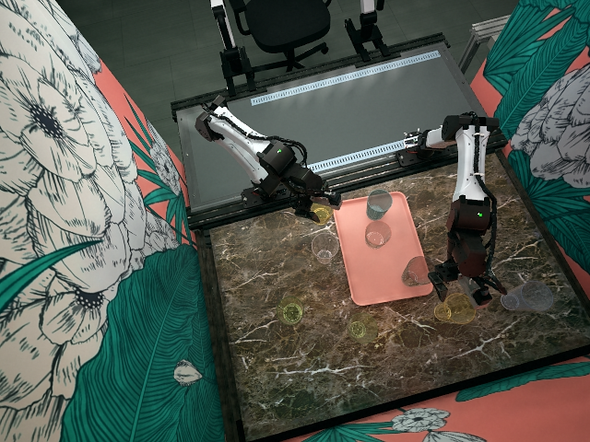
The span of the teal glass at <377, 204> from edge to edge is 4.2 in.
The teal glass at <377, 204> has a depth from the camera of 45.6 in.
The clear glass at <326, 242> lies at a distance from the tall yellow glass at <459, 303> of about 17.2 in.
